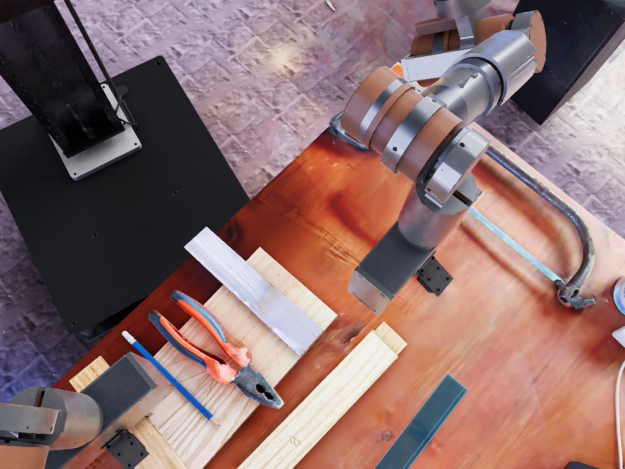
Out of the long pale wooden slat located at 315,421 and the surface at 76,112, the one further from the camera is the surface at 76,112.
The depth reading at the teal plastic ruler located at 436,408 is 77 cm.
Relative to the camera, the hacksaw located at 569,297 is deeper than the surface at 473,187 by 34 cm.
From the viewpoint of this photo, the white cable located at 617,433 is 76 cm away.
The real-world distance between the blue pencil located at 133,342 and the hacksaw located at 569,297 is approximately 58 cm.
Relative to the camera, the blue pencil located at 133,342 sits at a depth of 76 cm.
